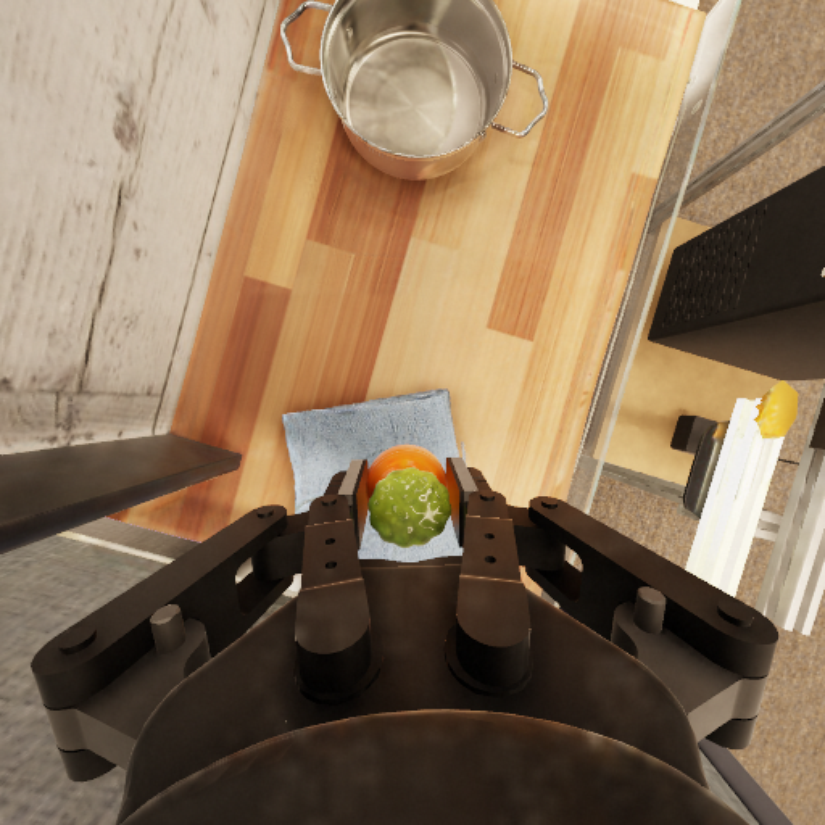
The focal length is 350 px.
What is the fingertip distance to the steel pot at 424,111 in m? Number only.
0.217
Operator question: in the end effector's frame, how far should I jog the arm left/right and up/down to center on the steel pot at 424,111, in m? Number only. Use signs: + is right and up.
(0.012, 0.192)
